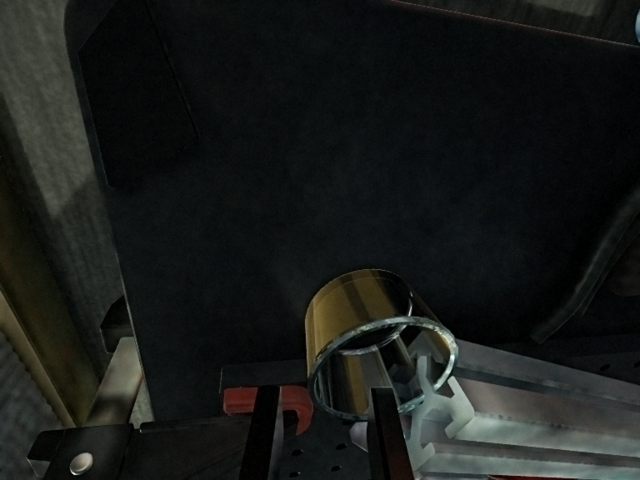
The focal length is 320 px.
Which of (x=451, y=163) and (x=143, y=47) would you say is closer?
(x=143, y=47)

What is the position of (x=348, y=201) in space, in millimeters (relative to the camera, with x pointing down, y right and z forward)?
(-14, 10, 118)

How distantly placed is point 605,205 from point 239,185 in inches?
6.06

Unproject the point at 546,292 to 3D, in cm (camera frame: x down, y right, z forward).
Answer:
(2.7, 11.5, 16.5)

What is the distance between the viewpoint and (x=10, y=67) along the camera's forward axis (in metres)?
0.683

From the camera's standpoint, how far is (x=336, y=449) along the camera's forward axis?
0.185 meters

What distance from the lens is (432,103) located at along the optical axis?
10.5 cm

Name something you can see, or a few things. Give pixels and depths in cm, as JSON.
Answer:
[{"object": "shiny cup", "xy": [366, 316], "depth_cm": 10.8}]

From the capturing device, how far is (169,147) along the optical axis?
0.094 meters

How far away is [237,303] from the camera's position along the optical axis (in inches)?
5.25

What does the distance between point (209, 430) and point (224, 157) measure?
0.373 feet

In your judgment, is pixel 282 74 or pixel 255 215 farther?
pixel 255 215

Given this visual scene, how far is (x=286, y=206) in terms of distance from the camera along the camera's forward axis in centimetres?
11.4

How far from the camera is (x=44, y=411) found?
0.159 metres

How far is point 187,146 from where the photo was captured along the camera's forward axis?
0.323 feet

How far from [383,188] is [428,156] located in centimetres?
1.9

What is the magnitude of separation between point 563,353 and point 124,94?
0.759 ft

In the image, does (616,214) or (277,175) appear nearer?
(277,175)
